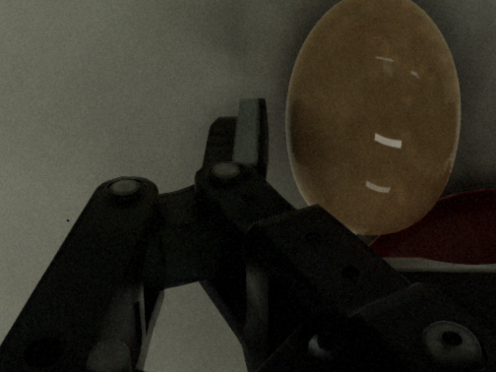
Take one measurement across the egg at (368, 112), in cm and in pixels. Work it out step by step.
Physical span ~ 4.2 cm
Edges: (285, 112), (460, 112)
Apparent span = 460 - 285 = 175 px
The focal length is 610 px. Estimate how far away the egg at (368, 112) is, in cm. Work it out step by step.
Distance from the camera = focal length * physical span / apparent span = 610 * 4.2 / 175 = 14.6 cm
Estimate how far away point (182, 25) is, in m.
0.172
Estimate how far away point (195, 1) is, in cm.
16.9
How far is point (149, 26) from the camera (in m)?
0.172
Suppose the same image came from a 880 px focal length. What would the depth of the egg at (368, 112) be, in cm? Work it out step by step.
Distance from the camera = focal length * physical span / apparent span = 880 * 4.2 / 175 = 21.1 cm
